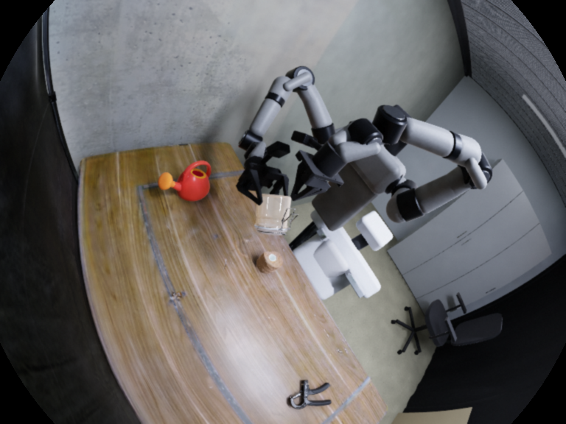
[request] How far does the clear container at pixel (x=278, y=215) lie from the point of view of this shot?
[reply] 18.5 in.
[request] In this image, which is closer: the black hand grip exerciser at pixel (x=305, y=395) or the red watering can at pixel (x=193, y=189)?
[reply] The black hand grip exerciser.
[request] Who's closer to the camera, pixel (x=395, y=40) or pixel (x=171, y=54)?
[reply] Pixel (x=171, y=54).
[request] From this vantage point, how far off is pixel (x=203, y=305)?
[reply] 22.1 in.
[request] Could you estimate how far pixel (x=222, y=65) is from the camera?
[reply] 26.2 in.
